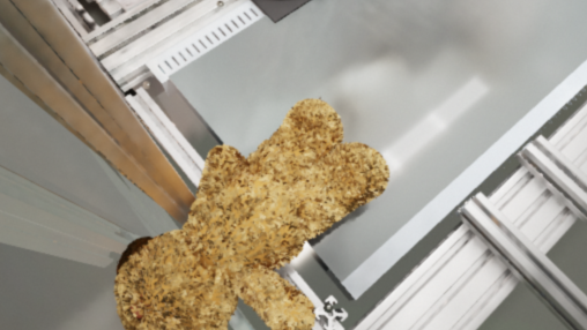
The brown teddy bear at <331, 177> from the surface at <245, 194>, distance? [millimeters] Answer in JSON. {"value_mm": 93}
The surface at <339, 96> from the surface at <294, 158>, distance? [millimeters] Answer in JSON. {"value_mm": 139}
The surface at <421, 322> from the surface at <520, 129>, distance? [millimeters] Answer in JSON. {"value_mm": 281}
The surface at <140, 306> from the surface at <184, 79>, distance? [millimeters] Answer in JSON. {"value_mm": 295}
camera to the brown teddy bear at <331, 177> distance pls
[millimeters] Answer in JSON. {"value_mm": 426}
Depth reading at the surface at <245, 194>? [millimeters] Answer in JSON. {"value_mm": 404}
Find the distance between the surface at <520, 129> and the camera. [millimeters] Answer in JSON. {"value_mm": 513}
Find the depth of the surface at <140, 306>. [millimeters] Answer in JSON. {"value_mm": 361}
